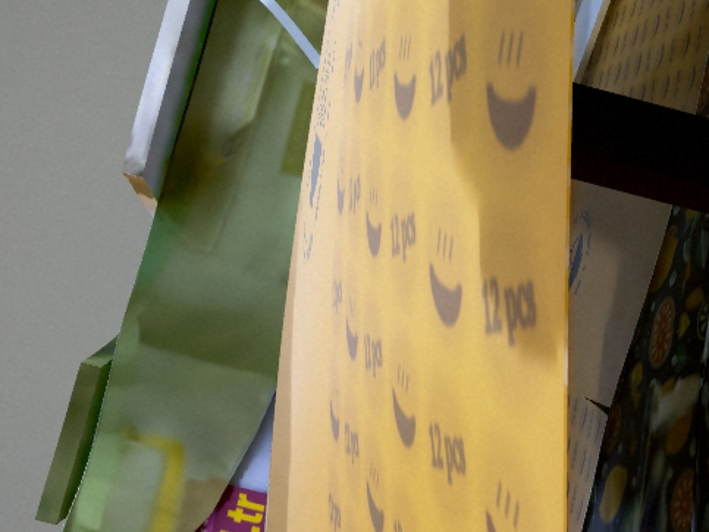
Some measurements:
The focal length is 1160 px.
The dark wooden stool seen at (706,159) sits 0.54 metres from the camera.
In terms of distance to the camera, between the spot at (369,205) and the spot at (432,459) the larger belongs to the spot at (369,205).
From the lens, the spot at (615,444) is about 0.82 metres away.
